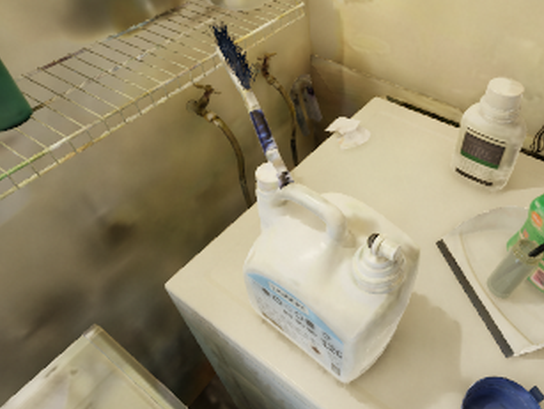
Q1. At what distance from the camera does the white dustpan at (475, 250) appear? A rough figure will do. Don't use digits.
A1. twenty-eight inches

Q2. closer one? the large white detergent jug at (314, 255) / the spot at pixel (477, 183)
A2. the large white detergent jug at (314, 255)

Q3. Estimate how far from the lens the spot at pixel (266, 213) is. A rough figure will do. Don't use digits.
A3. twenty-two inches

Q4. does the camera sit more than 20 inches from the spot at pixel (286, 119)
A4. yep

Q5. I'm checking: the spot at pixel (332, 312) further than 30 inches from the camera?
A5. nope

